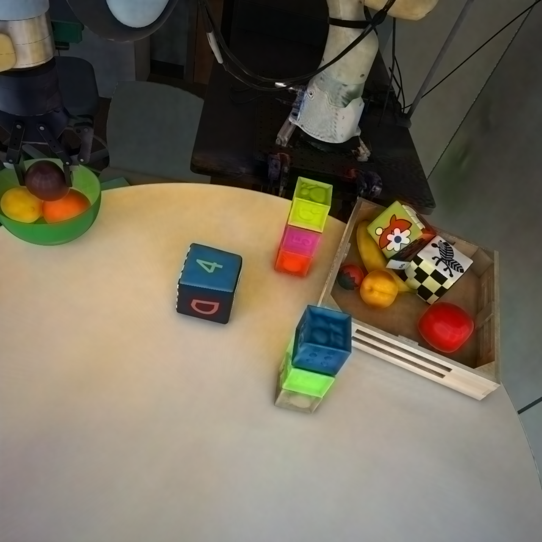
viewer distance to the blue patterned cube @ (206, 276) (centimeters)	59.1
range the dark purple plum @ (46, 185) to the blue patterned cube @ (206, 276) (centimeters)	24.5
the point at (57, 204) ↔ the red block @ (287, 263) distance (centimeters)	36.9
